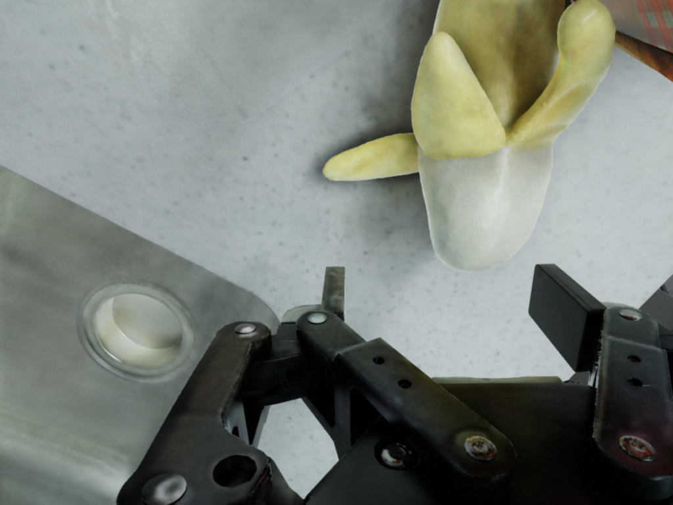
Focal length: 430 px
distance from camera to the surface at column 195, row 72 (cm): 19.4
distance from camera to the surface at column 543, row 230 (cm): 22.1
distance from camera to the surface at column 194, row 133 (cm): 20.4
